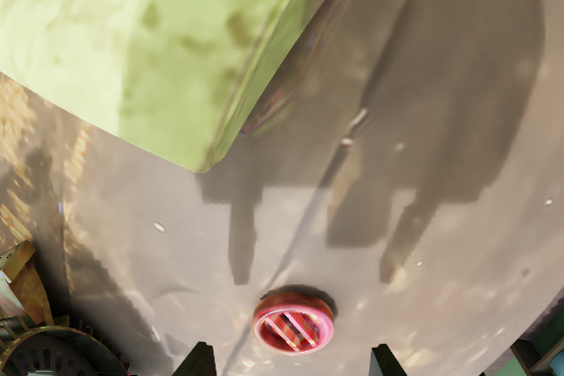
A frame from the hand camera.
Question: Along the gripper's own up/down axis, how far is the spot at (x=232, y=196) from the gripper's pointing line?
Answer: up: 7.8 cm

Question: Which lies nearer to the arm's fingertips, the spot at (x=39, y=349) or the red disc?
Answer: the red disc

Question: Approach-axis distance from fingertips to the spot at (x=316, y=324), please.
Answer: approx. 4.7 cm

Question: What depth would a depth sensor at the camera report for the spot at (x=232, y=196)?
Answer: approx. 13.5 cm

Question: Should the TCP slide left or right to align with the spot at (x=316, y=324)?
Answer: right

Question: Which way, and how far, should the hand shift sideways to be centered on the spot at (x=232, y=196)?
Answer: left: 2.8 cm

